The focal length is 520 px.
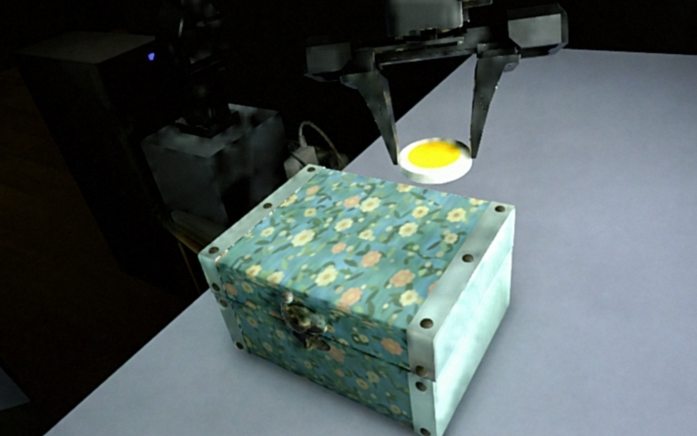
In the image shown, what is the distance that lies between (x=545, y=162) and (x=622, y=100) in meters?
0.170

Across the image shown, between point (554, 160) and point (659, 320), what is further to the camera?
point (554, 160)

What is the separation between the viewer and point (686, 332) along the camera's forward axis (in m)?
0.333

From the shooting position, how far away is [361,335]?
0.276 metres

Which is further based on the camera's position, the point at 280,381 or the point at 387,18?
the point at 280,381

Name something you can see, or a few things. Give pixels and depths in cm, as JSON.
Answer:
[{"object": "teal patterned box", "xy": [383, 271], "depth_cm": 28.9}]

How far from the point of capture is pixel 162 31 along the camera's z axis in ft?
2.003

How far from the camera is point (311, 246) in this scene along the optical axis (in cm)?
31.7

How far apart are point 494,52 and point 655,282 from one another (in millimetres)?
200

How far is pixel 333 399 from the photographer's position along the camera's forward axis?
1.080 feet

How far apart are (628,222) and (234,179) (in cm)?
46.5

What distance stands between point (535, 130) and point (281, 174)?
361mm

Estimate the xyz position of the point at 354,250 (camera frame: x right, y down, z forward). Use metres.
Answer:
(0.004, 0.019, 0.308)

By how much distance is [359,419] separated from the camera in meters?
0.315

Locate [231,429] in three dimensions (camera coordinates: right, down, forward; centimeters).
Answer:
(-7.2, 13.1, 32.2)

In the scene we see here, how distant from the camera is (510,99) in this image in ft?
2.141

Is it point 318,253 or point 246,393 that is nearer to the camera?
point 318,253

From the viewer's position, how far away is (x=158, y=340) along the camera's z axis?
0.394m
